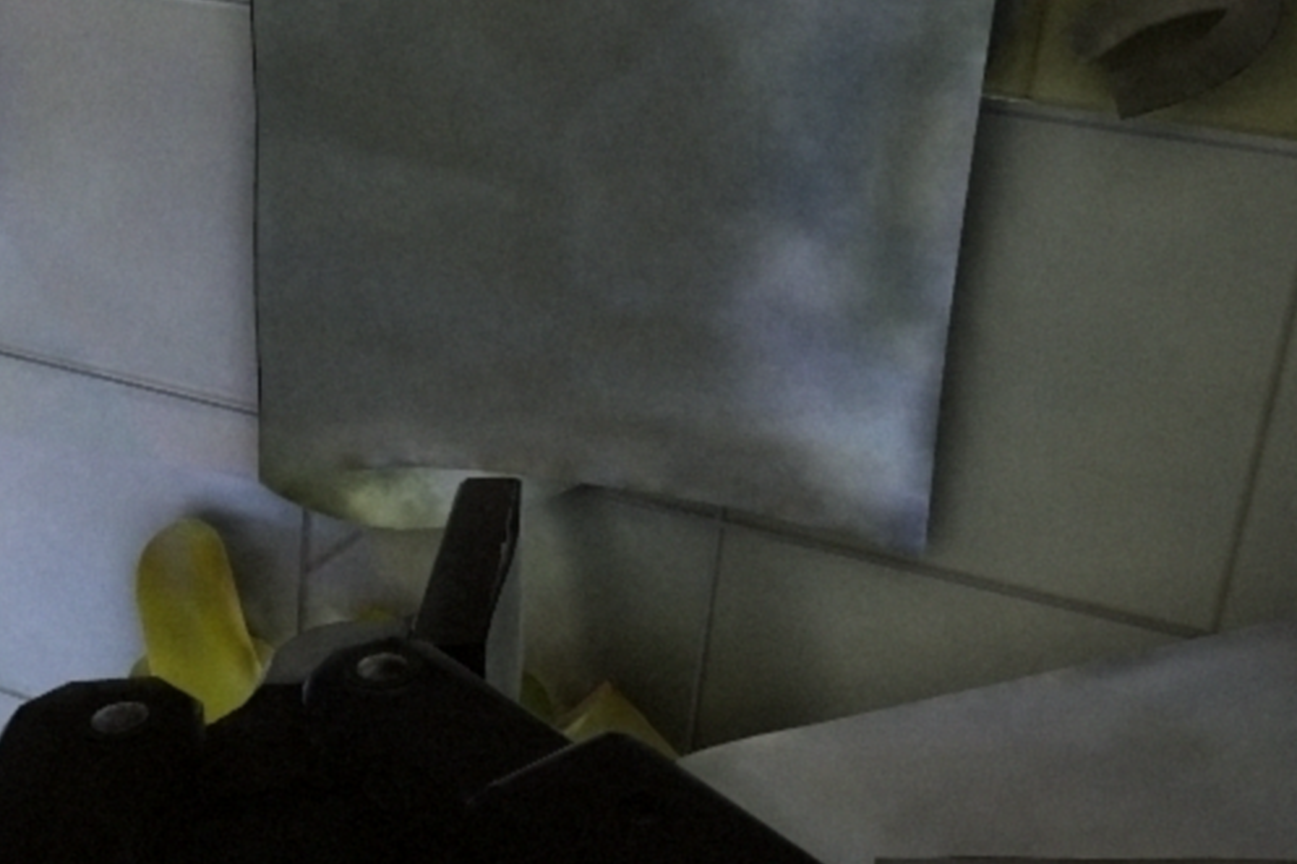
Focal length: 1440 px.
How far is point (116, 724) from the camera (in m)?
0.101
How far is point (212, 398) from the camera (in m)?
0.381
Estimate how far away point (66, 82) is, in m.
0.372
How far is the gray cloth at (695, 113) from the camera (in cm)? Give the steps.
Physical size ≈ 16.2 cm
Edge pixels: (255, 91), (975, 128)
Size in pixels = √((975 - 255)² + (128 - 91)²) = 721 px
Depth = focal length · physical size / size in pixels = 1440 · 16.2 / 721 = 32.4 cm
